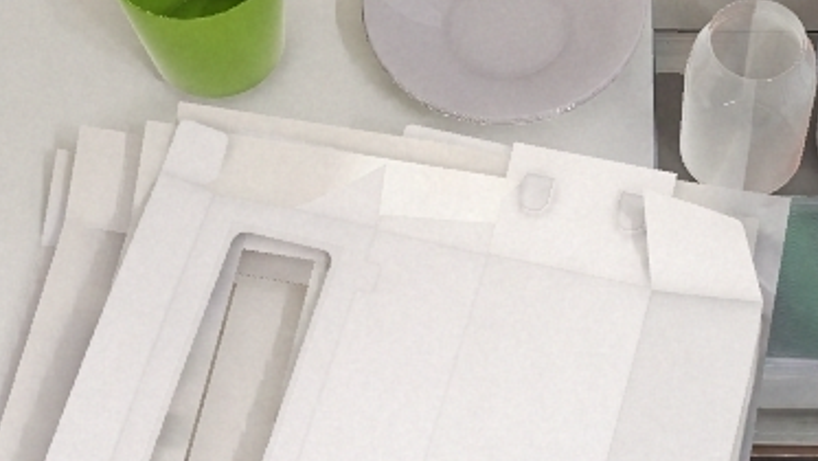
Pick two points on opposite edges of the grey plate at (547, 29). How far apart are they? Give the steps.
Real size: about 21.8 cm
Opposite edges: (361, 1), (646, 1)
Apparent size = 646 - 361 = 285 px
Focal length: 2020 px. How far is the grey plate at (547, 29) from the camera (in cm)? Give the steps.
Depth = focal length * real size / apparent size = 2020 * 21.8 / 285 = 154.5 cm
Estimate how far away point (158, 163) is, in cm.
144.3
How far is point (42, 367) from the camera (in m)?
1.440
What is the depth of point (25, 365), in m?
1.440
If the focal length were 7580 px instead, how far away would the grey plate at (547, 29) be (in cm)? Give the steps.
Depth = focal length * real size / apparent size = 7580 * 21.8 / 285 = 579.8 cm
